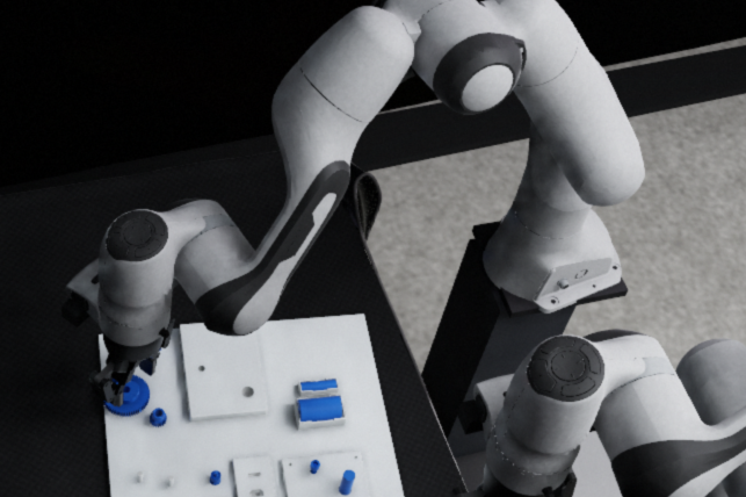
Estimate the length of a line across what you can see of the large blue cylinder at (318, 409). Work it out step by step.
True span ≈ 6.1 cm
Opposite edges: (298, 411), (342, 407)
Span in the image = sqrt((342 - 298)^2 + (411 - 407)^2) = 44 px
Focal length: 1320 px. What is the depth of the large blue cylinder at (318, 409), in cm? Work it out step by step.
Distance from the camera = focal length * true span / span in the image = 1320 * 6.1 / 44 = 183.0 cm
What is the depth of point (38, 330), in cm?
184.4
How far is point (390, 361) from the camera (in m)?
1.929
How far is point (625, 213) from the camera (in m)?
3.273
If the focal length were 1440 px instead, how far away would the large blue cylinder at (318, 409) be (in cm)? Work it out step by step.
Distance from the camera = focal length * true span / span in the image = 1440 * 6.1 / 44 = 199.6 cm
